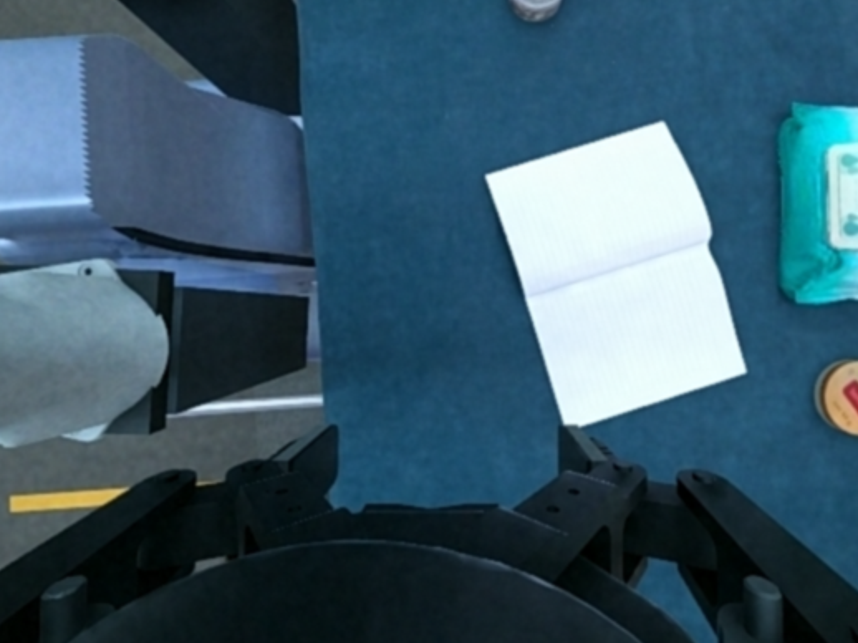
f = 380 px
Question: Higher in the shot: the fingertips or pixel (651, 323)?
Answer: pixel (651, 323)

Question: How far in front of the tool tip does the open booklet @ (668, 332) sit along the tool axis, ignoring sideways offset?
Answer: about 26.1 cm

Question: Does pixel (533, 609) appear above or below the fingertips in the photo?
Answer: below

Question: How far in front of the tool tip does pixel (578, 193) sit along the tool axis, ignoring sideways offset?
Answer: about 25.5 cm

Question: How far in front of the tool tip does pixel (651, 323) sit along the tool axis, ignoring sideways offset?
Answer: about 26.0 cm

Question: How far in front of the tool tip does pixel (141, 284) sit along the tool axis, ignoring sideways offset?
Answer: about 24.0 cm

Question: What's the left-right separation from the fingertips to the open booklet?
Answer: right: 22.5 cm

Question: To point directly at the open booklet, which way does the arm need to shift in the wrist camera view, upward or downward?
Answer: up

